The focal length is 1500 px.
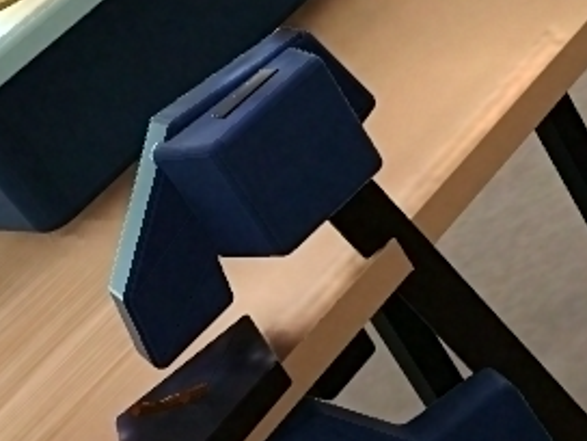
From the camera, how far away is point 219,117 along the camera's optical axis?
396mm

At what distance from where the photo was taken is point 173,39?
62.2cm

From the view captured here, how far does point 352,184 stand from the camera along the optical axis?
1.329 feet

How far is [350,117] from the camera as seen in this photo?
403mm

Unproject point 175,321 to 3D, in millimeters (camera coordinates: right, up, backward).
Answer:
(-32, -28, -413)

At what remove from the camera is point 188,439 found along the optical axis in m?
0.395

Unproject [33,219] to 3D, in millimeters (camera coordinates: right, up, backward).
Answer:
(-104, 0, -596)

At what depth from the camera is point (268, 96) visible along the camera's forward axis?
15.37 inches

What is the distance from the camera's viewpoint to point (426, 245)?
0.452m

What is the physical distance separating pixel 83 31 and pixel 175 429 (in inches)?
9.29

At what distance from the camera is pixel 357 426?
0.445m

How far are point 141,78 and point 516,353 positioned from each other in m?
0.216

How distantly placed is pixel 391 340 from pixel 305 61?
3.467ft

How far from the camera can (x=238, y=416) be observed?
1.300 ft

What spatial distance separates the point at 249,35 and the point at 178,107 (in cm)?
24.2

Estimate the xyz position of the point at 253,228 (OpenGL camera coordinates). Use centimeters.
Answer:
(-1.1, -0.2, -39.6)
